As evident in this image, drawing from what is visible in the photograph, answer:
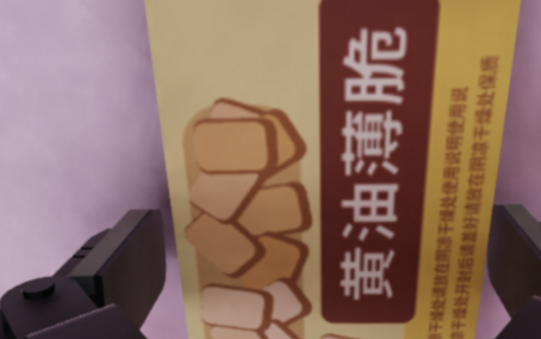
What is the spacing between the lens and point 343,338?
142 mm

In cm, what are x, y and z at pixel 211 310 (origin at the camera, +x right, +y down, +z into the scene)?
(-1.4, 3.4, 14.1)

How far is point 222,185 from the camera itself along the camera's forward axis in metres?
0.123

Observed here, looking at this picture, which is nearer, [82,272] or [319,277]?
[82,272]

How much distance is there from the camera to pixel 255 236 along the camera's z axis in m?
0.129

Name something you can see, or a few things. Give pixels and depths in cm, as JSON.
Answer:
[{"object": "yellow biscuit box", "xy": [330, 155], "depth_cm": 11.7}]

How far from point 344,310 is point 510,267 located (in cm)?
4.2

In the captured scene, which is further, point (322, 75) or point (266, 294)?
point (266, 294)

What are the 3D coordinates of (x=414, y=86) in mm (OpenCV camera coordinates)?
(30, -17, 107)

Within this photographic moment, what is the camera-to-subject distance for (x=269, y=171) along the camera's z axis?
120 mm

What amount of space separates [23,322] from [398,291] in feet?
0.262

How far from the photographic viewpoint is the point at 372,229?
12.5cm

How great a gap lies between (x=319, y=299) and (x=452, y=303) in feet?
0.108

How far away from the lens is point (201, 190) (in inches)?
4.88

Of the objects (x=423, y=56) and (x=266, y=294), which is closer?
(x=423, y=56)

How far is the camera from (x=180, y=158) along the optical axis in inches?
4.74

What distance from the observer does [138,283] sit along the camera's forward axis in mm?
131

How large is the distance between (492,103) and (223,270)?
0.239 ft
